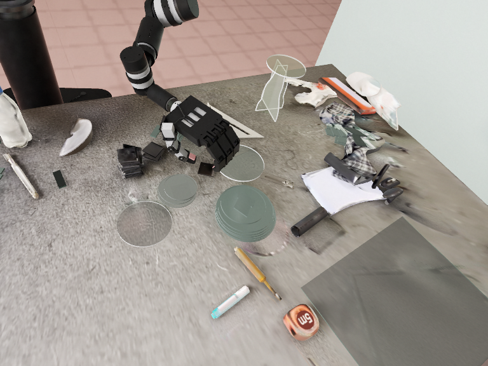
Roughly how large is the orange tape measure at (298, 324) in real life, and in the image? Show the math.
Physical span ≈ 7.5 cm
Edges: (289, 331), (315, 313)
Span in the image = sqrt((315 - 289)^2 + (331 - 313)^2) = 32 px
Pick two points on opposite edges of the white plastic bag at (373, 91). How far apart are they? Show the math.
Physical span ≈ 28.0 cm
Edges: (353, 72), (397, 115)
Span in the image = sqrt((397 - 353)^2 + (115 - 72)^2) = 62 px
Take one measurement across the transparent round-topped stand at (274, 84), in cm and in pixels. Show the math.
Physical span ≈ 23.3 cm
Edges: (261, 110), (291, 56)
Span in the image = sqrt((291 - 261)^2 + (110 - 56)^2) = 62 px
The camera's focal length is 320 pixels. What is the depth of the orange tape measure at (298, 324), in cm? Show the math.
Depth = focal length * physical span / span in the image = 320 * 7.5 / 32 = 75.0 cm
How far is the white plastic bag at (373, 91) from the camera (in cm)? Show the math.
Depth = focal length * physical span / span in the image = 320 * 28.0 / 62 = 144.5 cm
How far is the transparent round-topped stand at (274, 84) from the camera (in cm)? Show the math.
Depth = focal length * physical span / span in the image = 320 * 23.3 / 62 = 120.3 cm
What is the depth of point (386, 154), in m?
1.28
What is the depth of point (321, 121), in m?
1.34
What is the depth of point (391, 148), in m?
1.32
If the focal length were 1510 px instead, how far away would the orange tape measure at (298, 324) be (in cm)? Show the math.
Depth = focal length * physical span / span in the image = 1510 * 7.5 / 32 = 353.9 cm
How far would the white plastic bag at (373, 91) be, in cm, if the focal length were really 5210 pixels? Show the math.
Depth = focal length * physical span / span in the image = 5210 * 28.0 / 62 = 2352.9 cm
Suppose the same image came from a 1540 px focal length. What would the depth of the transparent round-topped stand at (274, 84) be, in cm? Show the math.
Depth = focal length * physical span / span in the image = 1540 * 23.3 / 62 = 578.7 cm
